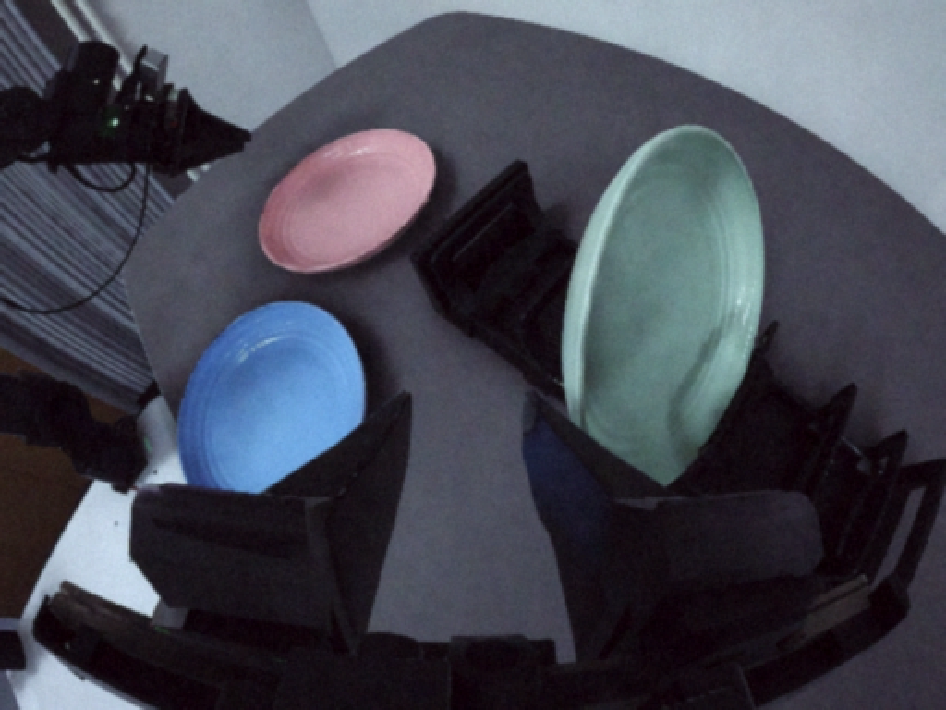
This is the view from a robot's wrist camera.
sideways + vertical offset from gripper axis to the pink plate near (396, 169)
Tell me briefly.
69 millimeters left and 60 millimeters up should do it.
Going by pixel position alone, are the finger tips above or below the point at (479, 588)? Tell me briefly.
The finger tips appear above the point at (479, 588) in the image.
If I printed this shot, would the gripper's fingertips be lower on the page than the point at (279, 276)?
Yes.
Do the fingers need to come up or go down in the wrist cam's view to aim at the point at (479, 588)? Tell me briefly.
Down, in the camera frame.
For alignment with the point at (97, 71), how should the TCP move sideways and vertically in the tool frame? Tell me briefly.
Shift it 327 millimeters left and 205 millimeters up.
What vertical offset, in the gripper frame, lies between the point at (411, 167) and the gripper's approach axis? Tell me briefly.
62 millimeters up in the tool frame.
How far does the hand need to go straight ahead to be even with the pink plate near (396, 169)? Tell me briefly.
364 millimeters forward.
